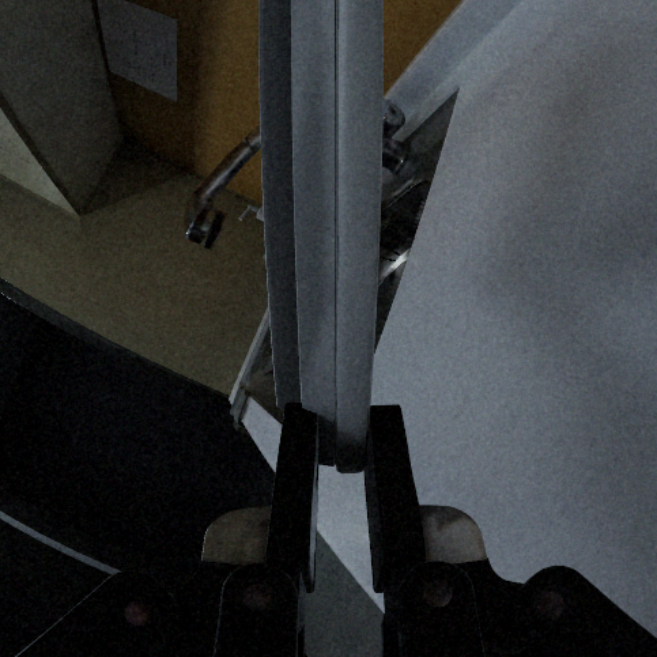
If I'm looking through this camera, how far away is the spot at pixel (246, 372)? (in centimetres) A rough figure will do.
About 119 centimeters
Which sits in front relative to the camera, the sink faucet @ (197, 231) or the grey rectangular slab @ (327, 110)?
The grey rectangular slab
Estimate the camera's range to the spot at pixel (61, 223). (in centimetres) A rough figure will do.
About 112 centimeters
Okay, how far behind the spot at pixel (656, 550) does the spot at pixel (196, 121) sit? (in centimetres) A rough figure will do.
About 85 centimeters
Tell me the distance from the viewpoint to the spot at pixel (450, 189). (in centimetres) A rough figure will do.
About 36 centimeters
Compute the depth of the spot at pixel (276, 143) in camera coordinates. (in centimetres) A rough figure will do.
About 7 centimeters
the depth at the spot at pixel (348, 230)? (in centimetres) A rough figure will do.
About 6 centimeters
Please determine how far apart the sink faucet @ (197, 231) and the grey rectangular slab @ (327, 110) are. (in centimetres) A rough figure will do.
About 53 centimeters
